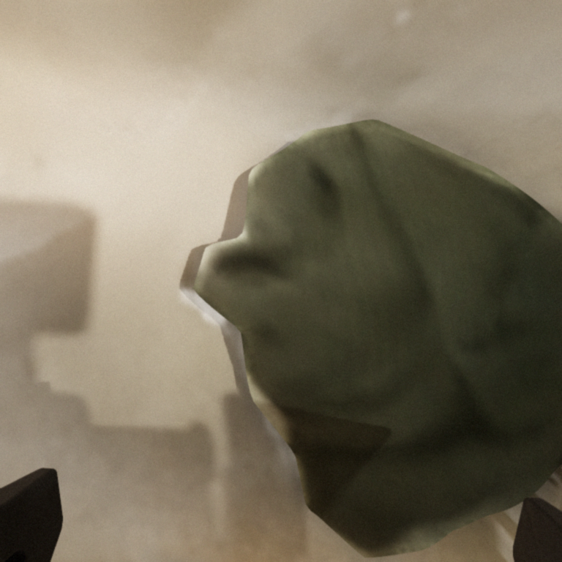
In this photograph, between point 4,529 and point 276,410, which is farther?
point 276,410

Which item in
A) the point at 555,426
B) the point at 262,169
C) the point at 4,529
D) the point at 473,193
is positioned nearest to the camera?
the point at 4,529

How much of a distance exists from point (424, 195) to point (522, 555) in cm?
10.3

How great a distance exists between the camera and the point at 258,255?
0.588 ft

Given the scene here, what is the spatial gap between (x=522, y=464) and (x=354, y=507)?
58 millimetres

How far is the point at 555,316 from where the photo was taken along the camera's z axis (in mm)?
147

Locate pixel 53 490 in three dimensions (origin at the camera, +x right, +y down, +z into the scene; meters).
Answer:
(-0.043, 0.040, 0.108)

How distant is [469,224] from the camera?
161 millimetres

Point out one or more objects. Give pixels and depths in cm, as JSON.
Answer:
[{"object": "dark green cloth", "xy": [339, 286], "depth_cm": 16.2}]

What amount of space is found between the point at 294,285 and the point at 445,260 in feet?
0.145

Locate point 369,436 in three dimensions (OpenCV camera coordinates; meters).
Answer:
(0.025, 0.044, 0.162)

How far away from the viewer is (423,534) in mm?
161

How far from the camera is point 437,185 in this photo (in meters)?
0.174

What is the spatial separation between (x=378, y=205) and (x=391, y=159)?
0.020 meters

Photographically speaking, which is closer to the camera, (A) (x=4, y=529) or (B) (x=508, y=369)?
(A) (x=4, y=529)

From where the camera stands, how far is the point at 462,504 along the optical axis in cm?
15.0

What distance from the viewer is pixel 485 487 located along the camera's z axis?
145 mm

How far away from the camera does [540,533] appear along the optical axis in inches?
3.87
